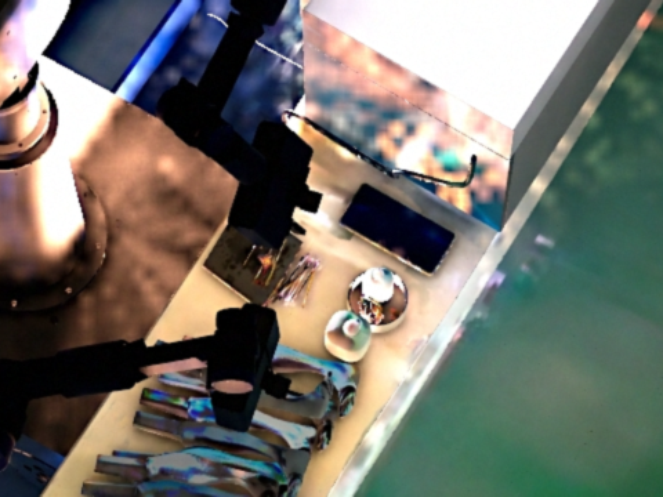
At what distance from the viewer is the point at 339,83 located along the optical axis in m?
4.574

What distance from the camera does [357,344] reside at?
459.9 cm

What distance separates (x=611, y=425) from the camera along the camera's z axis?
463.8cm

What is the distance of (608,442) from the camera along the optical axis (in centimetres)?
463.0

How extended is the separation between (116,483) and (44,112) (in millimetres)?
541

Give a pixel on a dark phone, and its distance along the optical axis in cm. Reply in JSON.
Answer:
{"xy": [402, 227], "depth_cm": 471.9}

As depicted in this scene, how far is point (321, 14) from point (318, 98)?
27.8 cm

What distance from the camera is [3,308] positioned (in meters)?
5.113

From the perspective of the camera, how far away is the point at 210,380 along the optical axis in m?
4.168

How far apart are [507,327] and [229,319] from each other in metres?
0.647

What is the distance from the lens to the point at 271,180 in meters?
4.352

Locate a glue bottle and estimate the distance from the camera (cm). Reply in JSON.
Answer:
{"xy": [355, 344], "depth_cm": 459.9}

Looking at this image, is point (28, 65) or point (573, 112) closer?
point (28, 65)

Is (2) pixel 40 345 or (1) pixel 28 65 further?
(2) pixel 40 345

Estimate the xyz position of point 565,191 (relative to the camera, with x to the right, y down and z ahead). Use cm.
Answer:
(33.7, -8.3, 475.4)

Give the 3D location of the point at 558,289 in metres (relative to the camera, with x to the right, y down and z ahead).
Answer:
(0.324, 0.058, 4.705)

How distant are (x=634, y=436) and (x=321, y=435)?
44.1 cm

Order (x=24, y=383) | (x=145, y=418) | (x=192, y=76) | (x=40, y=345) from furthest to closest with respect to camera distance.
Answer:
(x=192, y=76)
(x=40, y=345)
(x=145, y=418)
(x=24, y=383)

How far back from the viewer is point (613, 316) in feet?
15.394

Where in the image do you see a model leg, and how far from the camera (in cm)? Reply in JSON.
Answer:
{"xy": [178, 463], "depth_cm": 453.1}

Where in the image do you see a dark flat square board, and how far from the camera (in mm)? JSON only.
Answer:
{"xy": [239, 260], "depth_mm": 4697}
